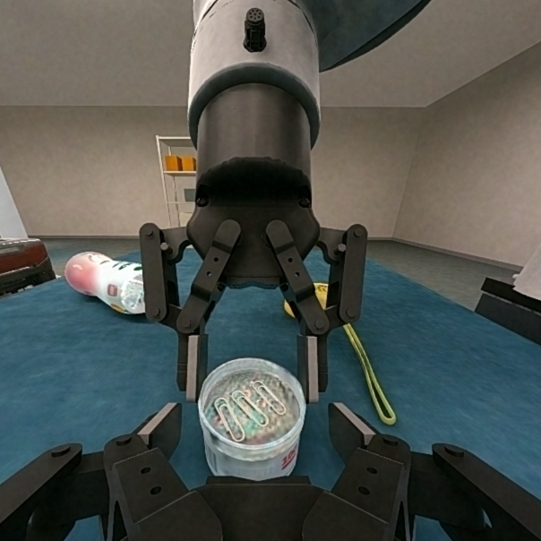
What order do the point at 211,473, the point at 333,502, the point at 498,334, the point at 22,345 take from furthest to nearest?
the point at 498,334 > the point at 22,345 > the point at 211,473 > the point at 333,502

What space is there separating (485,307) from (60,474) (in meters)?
0.56

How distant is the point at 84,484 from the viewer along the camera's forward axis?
55 millimetres

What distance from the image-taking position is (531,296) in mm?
342

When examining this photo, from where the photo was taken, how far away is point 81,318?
0.25 metres

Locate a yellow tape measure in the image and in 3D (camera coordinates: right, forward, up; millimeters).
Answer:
(382, 416), at (75, 142, -103)

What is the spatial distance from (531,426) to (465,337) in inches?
4.73

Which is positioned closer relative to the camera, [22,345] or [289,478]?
[289,478]

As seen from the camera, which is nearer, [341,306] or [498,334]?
[341,306]

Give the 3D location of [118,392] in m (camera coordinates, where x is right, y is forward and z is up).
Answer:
(-0.123, 0.145, -0.099)

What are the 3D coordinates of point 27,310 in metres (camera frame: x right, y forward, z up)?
(-0.348, 0.260, -0.059)

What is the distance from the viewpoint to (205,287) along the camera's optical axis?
11.3 centimetres

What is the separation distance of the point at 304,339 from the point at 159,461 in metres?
0.09

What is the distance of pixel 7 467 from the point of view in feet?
0.30

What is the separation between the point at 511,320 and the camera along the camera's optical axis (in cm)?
36.1

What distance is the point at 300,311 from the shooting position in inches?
4.77

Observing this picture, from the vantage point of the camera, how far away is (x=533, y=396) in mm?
177

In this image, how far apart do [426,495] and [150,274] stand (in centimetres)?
15.0
